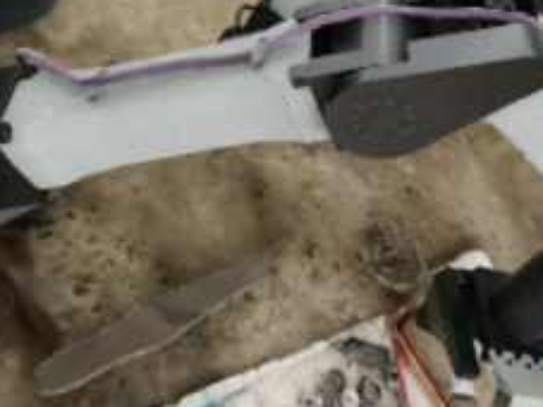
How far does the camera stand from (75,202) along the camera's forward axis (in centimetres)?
64.1

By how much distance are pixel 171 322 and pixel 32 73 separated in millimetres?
229

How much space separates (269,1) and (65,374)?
0.356 m

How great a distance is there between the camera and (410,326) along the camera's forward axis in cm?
73.3

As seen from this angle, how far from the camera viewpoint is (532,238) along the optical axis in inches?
36.99

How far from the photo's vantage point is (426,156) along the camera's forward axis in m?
0.916

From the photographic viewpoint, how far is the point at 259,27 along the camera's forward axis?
0.676m

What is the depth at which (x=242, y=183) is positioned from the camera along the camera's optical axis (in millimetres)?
741

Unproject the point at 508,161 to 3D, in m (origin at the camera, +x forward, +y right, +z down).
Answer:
(1.010, 0.350, -0.061)

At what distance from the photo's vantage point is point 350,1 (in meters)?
0.405

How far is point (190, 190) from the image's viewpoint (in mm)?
705

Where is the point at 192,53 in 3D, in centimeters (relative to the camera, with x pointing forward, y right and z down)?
(43.5, -4.5, -9.1)

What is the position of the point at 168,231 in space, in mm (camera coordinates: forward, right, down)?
(670, -88, 23)

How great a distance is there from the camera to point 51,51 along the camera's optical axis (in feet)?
2.329
